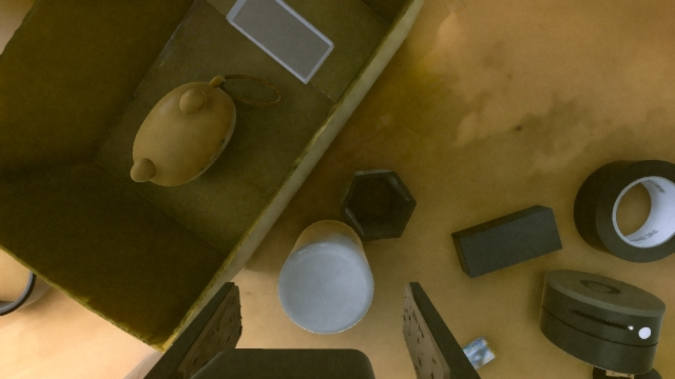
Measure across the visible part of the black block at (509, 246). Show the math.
True size: about 3.3 cm
Edges: (499, 217), (515, 264)
Size in the image = sqrt((515 - 499)^2 + (264 - 217)^2) = 50 px
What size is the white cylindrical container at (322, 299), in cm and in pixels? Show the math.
True size: about 6.4 cm
Edges: (306, 228), (340, 331)
Size in the image = sqrt((340 - 306)^2 + (331 - 228)^2) = 108 px
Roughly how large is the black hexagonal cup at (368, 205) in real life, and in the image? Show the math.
True size: about 4.3 cm
Edges: (339, 207), (416, 202)
Size in the image = sqrt((416 - 339)^2 + (207 - 202)^2) = 77 px
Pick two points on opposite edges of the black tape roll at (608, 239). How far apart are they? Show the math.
True size: about 6.7 cm
Edges: (624, 160), (624, 260)
Size in the image = 260 - 160 = 100 px
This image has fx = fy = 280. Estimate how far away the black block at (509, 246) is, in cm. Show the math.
Depth = focal length * true size / size in the image = 280 * 3.3 / 50 = 18.5 cm
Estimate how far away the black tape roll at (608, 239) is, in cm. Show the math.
Depth = focal length * true size / size in the image = 280 * 6.7 / 100 = 18.8 cm
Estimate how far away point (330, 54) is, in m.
0.185
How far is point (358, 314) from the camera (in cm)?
14.6
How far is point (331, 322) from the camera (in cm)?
14.7
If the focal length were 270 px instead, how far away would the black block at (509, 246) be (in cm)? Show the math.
Depth = focal length * true size / size in the image = 270 * 3.3 / 50 = 17.8 cm
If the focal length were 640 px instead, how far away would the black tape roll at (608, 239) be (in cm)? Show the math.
Depth = focal length * true size / size in the image = 640 * 6.7 / 100 = 42.9 cm
